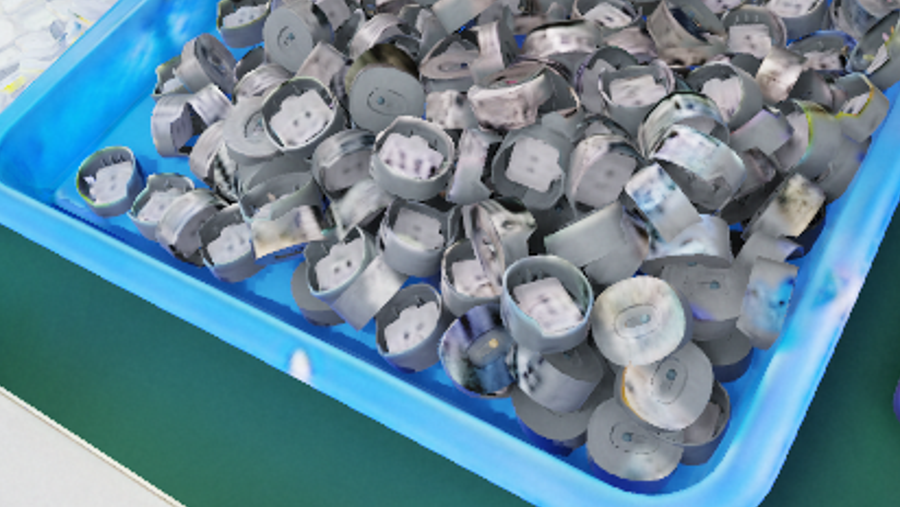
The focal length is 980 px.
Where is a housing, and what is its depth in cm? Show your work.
Position in the image: (560, 320)
Edges: (500, 304), (591, 304)
Size in the image = 591 - 500 = 91 px
Physical size ~ 2.7 cm
Distance = focal length * physical size / size in the image = 980 * 2.7 / 91 = 29.1 cm
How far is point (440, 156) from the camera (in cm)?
34.0
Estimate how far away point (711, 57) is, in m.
0.361
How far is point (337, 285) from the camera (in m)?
0.336
